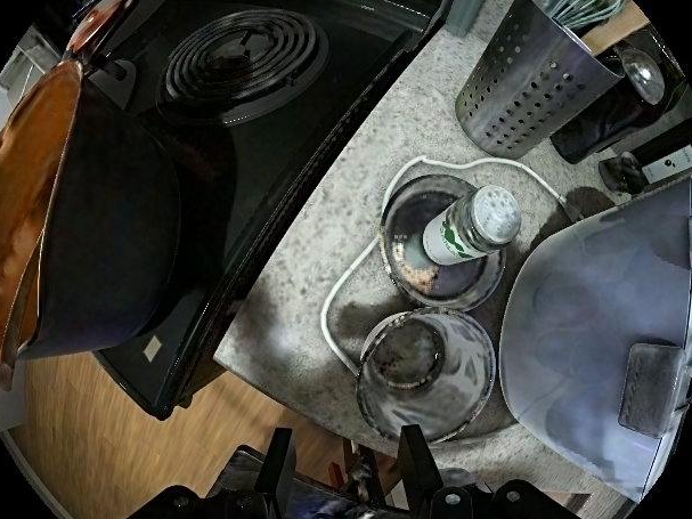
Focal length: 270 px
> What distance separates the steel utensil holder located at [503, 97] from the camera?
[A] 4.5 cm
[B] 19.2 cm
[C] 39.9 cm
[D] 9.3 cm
[B]
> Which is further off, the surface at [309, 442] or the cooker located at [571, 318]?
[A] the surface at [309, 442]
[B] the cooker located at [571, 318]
[A]
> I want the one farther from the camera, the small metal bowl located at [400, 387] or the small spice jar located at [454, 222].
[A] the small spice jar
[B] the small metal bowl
[B]
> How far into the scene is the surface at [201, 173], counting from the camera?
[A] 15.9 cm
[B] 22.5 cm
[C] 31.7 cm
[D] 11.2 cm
[B]
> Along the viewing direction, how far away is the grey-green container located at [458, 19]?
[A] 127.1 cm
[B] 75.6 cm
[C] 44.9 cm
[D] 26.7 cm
[D]
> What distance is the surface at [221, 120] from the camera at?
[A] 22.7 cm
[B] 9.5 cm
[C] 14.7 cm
[A]
